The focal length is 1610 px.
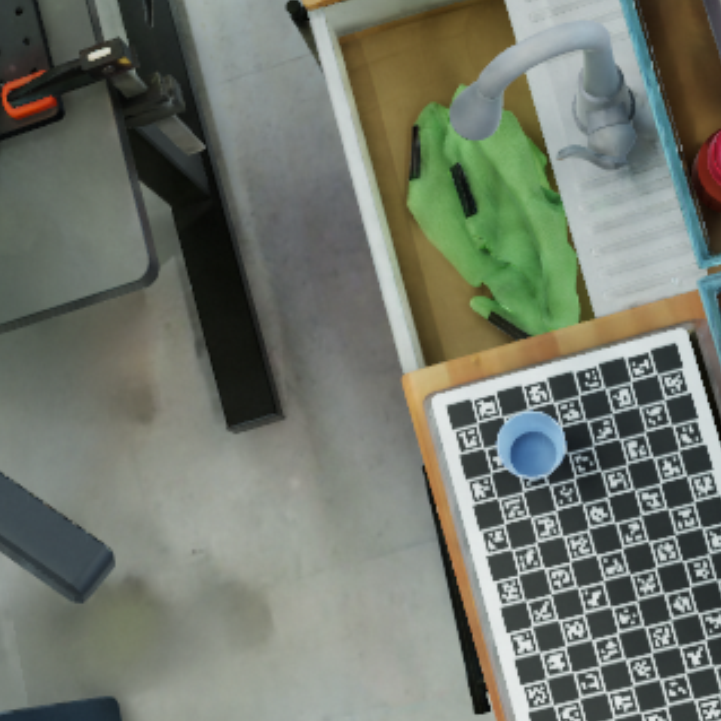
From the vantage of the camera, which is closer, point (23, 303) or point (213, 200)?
point (23, 303)

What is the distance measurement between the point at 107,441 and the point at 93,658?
10.28 inches

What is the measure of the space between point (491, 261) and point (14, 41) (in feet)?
1.443

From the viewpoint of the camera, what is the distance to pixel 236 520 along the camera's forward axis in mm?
1897

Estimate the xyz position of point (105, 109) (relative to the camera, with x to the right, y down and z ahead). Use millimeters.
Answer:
(-194, -190, 1222)

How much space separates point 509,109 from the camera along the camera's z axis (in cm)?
142.2

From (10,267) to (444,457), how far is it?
14.48 inches

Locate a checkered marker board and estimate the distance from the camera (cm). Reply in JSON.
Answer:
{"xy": [615, 557], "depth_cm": 121.3}

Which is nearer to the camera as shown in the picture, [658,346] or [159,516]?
[658,346]

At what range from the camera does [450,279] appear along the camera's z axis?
1395 millimetres

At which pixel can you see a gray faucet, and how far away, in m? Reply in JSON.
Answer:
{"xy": [484, 118], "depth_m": 1.165}

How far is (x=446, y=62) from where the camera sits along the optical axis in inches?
56.32

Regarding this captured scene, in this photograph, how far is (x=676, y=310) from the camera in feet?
4.185

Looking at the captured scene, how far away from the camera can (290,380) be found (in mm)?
1912

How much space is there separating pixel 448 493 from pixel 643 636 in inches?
7.38

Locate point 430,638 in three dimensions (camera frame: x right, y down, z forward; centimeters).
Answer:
(8.0, 31.8, 183.6)

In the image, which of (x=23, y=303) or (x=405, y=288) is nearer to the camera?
(x=23, y=303)

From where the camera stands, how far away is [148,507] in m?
1.918

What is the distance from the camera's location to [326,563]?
187.0 centimetres
